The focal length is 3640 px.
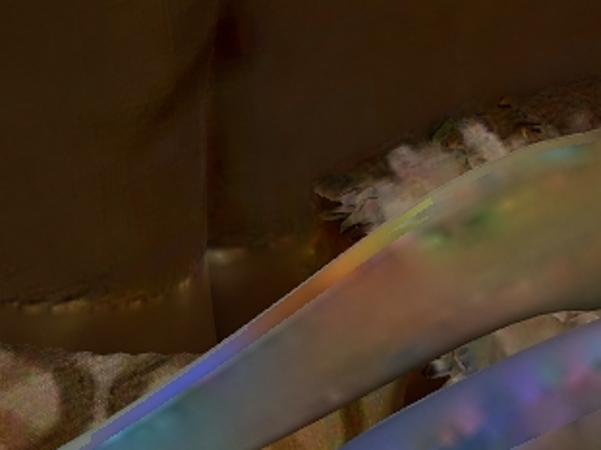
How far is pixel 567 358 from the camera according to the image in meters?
0.434

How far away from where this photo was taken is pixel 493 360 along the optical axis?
1.981 metres

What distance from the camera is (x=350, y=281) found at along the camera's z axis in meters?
0.441

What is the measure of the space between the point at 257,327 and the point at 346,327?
0.036ft

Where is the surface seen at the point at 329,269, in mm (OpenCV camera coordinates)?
(4, 5, 441)

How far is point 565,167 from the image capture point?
0.435m

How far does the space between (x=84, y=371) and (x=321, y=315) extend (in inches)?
56.17

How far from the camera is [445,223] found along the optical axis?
438mm

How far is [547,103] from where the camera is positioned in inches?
82.42

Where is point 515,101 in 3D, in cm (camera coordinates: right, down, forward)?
(12.3, -7.1, 208.6)

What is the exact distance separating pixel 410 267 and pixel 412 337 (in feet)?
0.036

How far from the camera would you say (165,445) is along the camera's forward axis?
1.483 feet

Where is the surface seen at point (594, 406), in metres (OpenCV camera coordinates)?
(0.035, 0.022, 0.434)

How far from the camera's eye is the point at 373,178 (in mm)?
2037

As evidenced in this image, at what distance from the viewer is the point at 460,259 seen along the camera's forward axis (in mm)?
441

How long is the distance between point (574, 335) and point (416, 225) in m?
0.023
